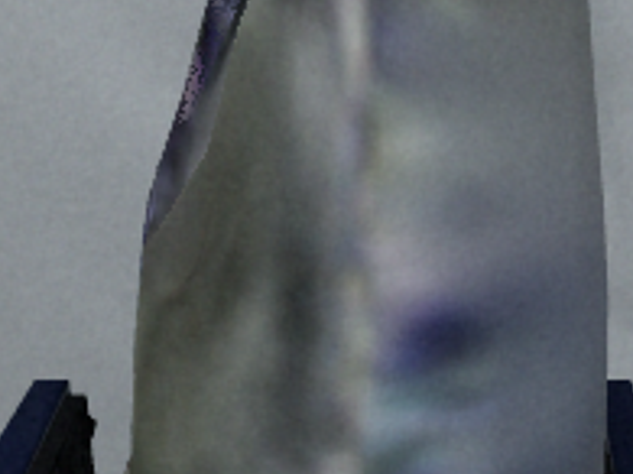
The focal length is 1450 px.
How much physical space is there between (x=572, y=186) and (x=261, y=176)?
29mm

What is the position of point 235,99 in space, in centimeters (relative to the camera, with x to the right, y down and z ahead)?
(-0.8, -1.3, 13.7)

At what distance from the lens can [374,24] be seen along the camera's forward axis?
0.390 feet

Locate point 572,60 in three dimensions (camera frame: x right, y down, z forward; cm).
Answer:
(2.2, -1.5, 12.5)

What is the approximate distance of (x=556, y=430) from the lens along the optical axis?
12.0 centimetres

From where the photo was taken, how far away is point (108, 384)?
331 mm

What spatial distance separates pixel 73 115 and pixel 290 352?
22.2 cm

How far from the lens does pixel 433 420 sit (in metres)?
0.116

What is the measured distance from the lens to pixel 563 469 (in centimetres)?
12.0

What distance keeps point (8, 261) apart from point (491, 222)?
0.763ft

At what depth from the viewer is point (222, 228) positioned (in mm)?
138

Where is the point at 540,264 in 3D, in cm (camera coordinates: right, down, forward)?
(1.8, 0.2, 11.9)

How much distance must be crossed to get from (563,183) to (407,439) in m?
0.025

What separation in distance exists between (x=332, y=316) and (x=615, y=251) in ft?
0.696

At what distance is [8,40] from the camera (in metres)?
0.337

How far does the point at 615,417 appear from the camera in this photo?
0.143m

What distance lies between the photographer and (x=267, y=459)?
0.122 m
